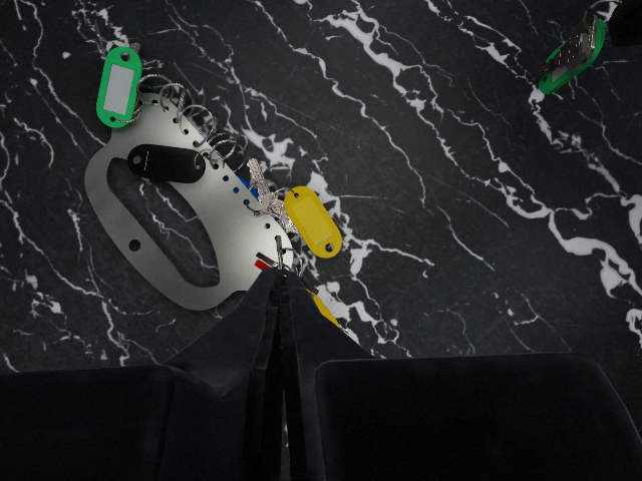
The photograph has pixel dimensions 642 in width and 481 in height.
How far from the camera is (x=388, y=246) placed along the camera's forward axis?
314 mm

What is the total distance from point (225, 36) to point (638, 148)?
0.935 feet

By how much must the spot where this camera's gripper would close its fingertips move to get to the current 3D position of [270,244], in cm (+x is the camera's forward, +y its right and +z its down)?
(16.2, -1.9, -0.5)

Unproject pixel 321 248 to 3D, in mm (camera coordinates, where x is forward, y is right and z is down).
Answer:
(308, 0, 5)

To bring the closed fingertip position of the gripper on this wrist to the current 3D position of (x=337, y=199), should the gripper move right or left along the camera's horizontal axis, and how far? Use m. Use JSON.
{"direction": "right", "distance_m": 0.022}

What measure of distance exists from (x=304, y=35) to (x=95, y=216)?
18.0cm

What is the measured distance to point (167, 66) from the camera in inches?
12.82

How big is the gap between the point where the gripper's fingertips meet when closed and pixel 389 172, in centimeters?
19.5

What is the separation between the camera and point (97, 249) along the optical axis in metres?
0.307

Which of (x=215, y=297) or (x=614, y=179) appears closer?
(x=215, y=297)

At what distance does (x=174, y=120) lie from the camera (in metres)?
0.321

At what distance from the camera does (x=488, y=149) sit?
325 mm

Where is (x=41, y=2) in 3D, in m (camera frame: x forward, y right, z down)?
(0.329, -0.186, -0.158)

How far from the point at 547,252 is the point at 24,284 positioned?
0.327 metres

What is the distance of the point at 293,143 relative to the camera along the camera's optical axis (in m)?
0.321

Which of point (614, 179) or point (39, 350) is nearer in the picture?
point (39, 350)

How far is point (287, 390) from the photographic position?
0.277 feet

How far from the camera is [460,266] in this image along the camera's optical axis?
31.4cm

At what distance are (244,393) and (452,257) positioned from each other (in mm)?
266

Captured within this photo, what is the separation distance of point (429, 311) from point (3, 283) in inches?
10.34

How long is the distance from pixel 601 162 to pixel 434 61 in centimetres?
12.9

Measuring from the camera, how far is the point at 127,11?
330 mm

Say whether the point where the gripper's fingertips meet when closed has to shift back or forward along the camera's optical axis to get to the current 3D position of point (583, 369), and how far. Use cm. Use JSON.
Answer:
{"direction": "back", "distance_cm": 10.6}

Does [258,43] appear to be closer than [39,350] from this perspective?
No

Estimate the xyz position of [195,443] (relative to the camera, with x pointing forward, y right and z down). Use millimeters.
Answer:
(38, -10, 15)
